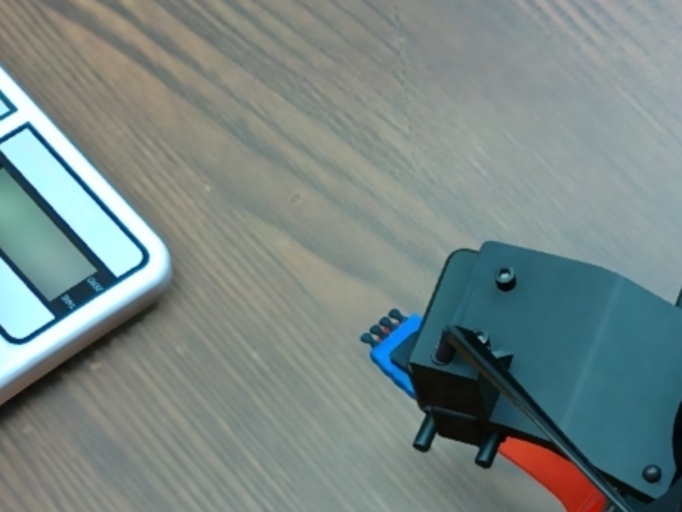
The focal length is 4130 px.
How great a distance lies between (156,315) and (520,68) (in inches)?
5.84

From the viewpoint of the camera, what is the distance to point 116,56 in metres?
1.375

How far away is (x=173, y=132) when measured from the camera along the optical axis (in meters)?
1.360

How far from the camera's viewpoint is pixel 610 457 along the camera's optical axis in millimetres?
1075

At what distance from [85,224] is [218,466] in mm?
92

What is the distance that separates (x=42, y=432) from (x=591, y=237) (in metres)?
0.188

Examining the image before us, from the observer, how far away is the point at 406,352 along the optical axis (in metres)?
1.218

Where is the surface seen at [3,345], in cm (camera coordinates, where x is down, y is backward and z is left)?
(2.8, -129.9, 10.6)

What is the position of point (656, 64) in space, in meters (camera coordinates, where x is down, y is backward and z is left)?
(-0.063, -1.361, -0.104)

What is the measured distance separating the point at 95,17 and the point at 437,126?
12.3 cm

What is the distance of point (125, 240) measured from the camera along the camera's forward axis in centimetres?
132.2

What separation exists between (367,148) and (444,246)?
0.147 feet

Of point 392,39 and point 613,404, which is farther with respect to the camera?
point 392,39

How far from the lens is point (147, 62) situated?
1.373m

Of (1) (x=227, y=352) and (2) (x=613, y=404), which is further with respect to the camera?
(1) (x=227, y=352)

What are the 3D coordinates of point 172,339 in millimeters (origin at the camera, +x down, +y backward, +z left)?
(27, -1323, 54)

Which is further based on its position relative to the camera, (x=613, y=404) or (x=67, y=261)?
(x=67, y=261)

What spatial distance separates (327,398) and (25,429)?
0.316 feet

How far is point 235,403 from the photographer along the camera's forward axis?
1.310m

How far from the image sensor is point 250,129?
135.9cm

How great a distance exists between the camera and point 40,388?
131.7 cm
